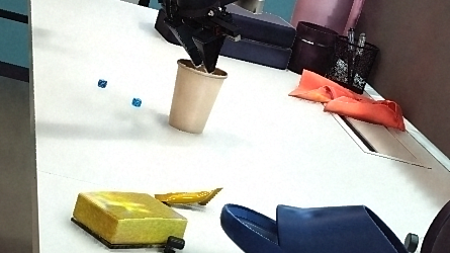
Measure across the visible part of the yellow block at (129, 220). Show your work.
Physical span ≈ 12.3 cm
Edge pixels: (71, 220), (188, 220)
Span in the image = 188 - 71 = 117 px
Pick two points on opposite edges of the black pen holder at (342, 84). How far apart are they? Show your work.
Physical span ≈ 8.1 cm
Edge pixels: (331, 55), (369, 70)
Span in the image = √((369 - 331)² + (70 - 55)²) = 41 px
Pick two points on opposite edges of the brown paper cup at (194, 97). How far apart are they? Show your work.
Physical span ≈ 6.2 cm
Edge pixels: (173, 91), (214, 103)
Span in the image = √((214 - 173)² + (103 - 91)²) = 43 px
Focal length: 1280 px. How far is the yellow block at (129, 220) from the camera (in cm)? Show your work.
Distance = focal length · physical span / span in the image = 1280 · 12.3 / 117 = 134.6 cm
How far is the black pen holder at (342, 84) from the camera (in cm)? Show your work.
Distance = focal length · physical span / span in the image = 1280 · 8.1 / 41 = 252.9 cm
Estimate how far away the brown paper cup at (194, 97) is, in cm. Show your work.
Distance = focal length · physical span / span in the image = 1280 · 6.2 / 43 = 184.6 cm
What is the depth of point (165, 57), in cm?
236.8
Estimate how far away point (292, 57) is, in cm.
260.1
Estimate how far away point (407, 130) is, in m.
2.35
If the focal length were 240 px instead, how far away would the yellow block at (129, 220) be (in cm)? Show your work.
Distance = focal length · physical span / span in the image = 240 · 12.3 / 117 = 25.2 cm
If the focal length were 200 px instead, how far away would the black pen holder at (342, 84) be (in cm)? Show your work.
Distance = focal length · physical span / span in the image = 200 · 8.1 / 41 = 39.5 cm
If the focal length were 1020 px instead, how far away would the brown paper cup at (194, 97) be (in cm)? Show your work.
Distance = focal length · physical span / span in the image = 1020 · 6.2 / 43 = 147.1 cm
